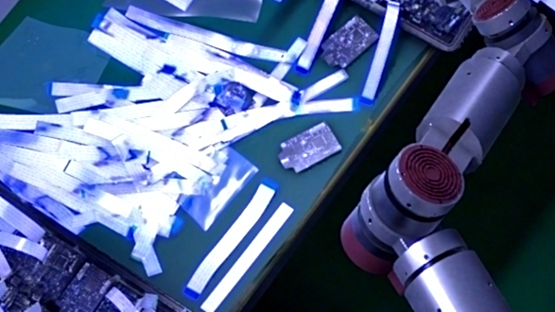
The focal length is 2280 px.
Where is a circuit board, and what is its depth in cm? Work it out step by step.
Pixel: (296, 150)
Endpoints: (281, 162), (333, 134)
Span in pixels = √((333 - 281)² + (162 - 134)²) = 59 px
True span ≈ 7.1 cm
Depth = focal length · true span / span in pixels = 2280 · 7.1 / 59 = 274.4 cm
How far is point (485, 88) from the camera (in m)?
2.307
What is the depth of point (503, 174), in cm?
364.2
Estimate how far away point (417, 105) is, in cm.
368.3
